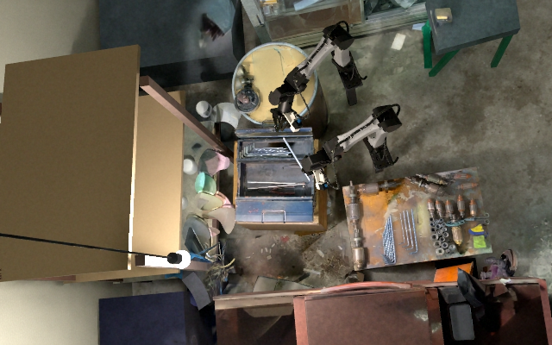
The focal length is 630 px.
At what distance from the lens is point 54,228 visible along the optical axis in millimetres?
2095

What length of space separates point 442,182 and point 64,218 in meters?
1.663

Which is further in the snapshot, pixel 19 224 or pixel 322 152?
pixel 322 152

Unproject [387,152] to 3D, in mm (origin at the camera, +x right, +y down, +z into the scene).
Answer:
(498, -90, 2808)

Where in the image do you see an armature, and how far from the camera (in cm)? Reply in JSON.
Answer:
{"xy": [456, 227], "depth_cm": 280.2}

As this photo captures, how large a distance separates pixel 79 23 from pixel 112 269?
1.647 meters

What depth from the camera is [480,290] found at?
2.590m

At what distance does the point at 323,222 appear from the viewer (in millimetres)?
3150

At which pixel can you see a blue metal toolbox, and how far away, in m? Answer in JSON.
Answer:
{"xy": [251, 201], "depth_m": 2.866}

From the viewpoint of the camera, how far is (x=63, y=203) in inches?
82.92

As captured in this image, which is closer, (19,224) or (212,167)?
(19,224)

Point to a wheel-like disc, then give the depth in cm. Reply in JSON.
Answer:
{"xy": [252, 98], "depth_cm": 291.2}

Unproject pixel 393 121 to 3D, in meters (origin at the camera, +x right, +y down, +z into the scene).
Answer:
(0.453, -0.198, 2.422)

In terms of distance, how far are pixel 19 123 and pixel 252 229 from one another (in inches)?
59.73

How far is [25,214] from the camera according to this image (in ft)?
6.962

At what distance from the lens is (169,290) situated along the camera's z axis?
344.3 centimetres

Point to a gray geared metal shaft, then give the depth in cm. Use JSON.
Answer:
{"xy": [357, 260], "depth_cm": 284.9}

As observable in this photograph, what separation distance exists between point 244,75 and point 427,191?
1007mm

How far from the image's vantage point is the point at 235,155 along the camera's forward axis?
10.117 ft

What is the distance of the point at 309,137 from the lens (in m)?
2.920

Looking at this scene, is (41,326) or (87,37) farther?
(87,37)
